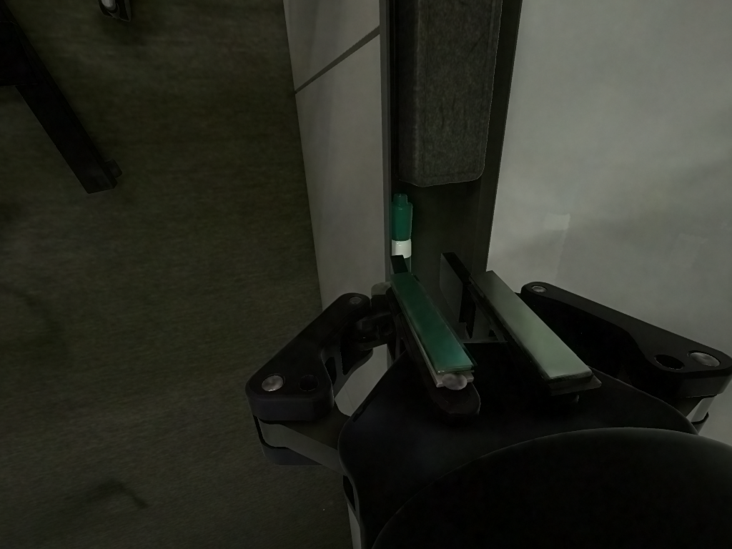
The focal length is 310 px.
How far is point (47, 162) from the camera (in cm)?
81.5
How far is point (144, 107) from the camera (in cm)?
83.6
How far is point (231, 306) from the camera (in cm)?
114.1
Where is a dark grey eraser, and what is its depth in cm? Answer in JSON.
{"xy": [439, 31], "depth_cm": 15.5}
